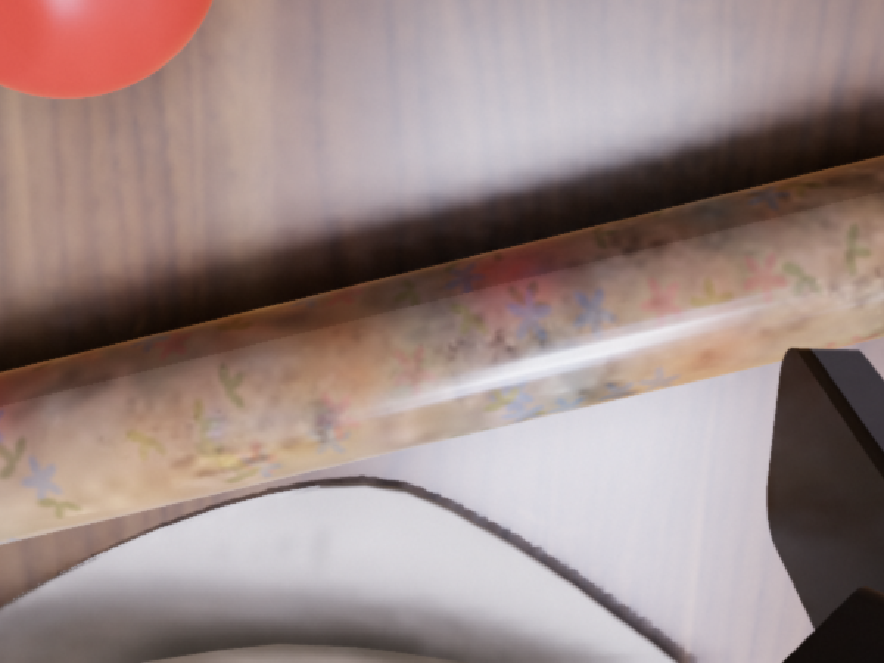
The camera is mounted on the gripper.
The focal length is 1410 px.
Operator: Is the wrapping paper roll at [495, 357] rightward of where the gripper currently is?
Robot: Yep
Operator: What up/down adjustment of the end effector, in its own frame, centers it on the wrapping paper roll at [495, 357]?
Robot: 52 mm down
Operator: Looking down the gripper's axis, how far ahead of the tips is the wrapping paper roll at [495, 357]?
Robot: 129 mm
